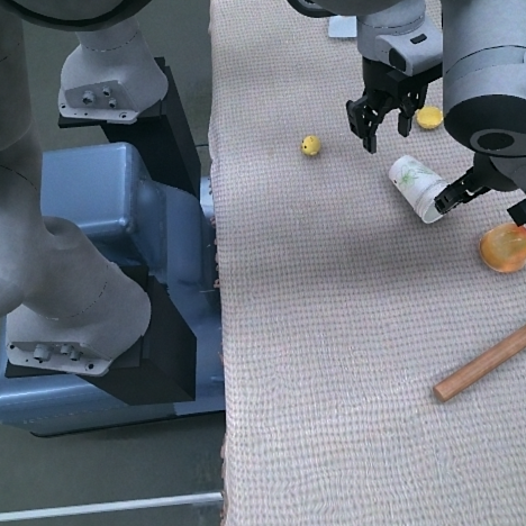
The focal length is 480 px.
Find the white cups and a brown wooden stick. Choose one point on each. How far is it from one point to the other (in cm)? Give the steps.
White cups: pixel (411, 170), depth ≈ 79.2 cm
Brown wooden stick: pixel (465, 377), depth ≈ 66.3 cm
Offset in the image plane ≈ 31.2 cm
Depth offset = 79.2 − 66.3 = 12.9 cm
Distance = √(offset in the image plane² + depth offset²) = √(31.2² + 12.9²) = 33.8 cm
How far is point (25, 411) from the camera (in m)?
1.057
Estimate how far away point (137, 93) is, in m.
0.923
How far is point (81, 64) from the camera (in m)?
0.887
